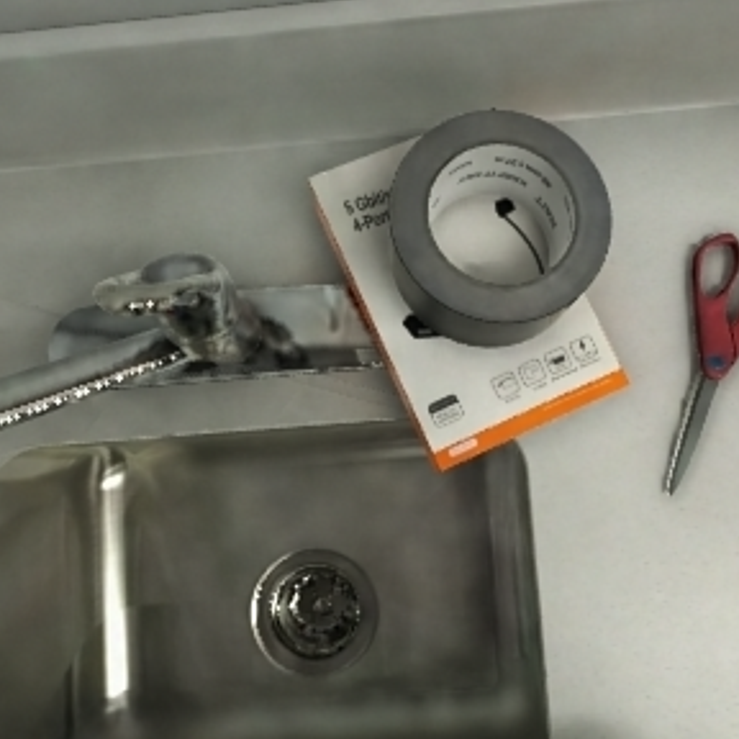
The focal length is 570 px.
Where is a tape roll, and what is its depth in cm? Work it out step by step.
Location: (581, 209)
Opposite edges: (500, 110), (500, 345)
Apparent span = 345 - 110 = 235 px
Physical span ≈ 12.3 cm
Distance from the camera = focal length · physical span / apparent span = 570 · 12.3 / 235 = 29.8 cm
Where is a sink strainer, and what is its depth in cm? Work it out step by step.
Location: (309, 609)
Opposite edges: (316, 567), (316, 653)
Apparent span = 653 - 567 = 86 px
Physical span ≈ 7.9 cm
Distance from the camera = focal length · physical span / apparent span = 570 · 7.9 / 86 = 52.4 cm
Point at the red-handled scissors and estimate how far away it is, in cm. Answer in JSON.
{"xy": [709, 332], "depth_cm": 37.1}
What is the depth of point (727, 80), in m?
0.371
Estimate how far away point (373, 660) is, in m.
0.519
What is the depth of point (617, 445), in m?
0.376
